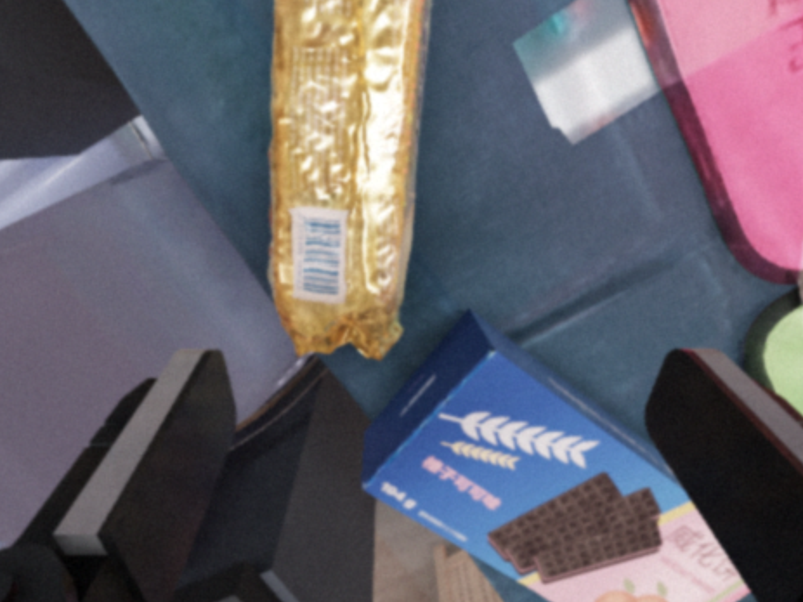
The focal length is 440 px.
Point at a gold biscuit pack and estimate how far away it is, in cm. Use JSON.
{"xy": [368, 49], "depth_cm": 14.3}
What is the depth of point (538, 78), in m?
0.193
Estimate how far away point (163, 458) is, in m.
0.062
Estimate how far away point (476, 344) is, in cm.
20.0
